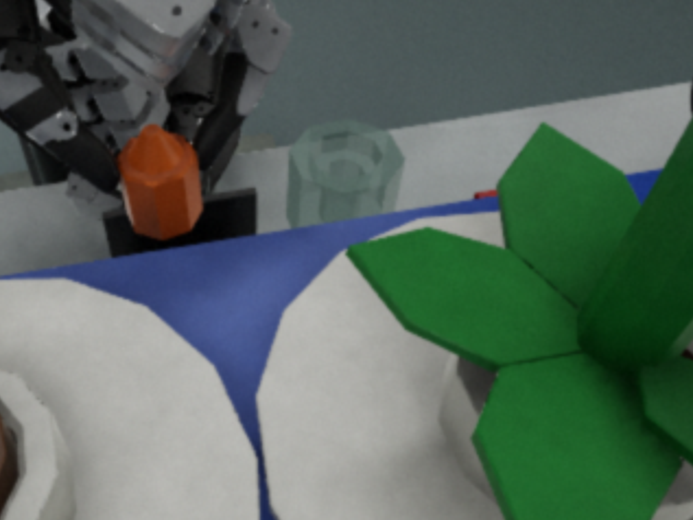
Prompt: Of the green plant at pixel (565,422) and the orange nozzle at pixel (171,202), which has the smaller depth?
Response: The green plant.

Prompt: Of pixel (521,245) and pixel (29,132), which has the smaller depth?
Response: Pixel (521,245).

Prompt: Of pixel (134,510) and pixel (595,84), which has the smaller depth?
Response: Pixel (134,510).

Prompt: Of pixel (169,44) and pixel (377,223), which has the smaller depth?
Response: Pixel (169,44).

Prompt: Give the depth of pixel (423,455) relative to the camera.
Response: 130 millimeters.

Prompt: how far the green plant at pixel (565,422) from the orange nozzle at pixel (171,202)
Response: 131 millimeters.

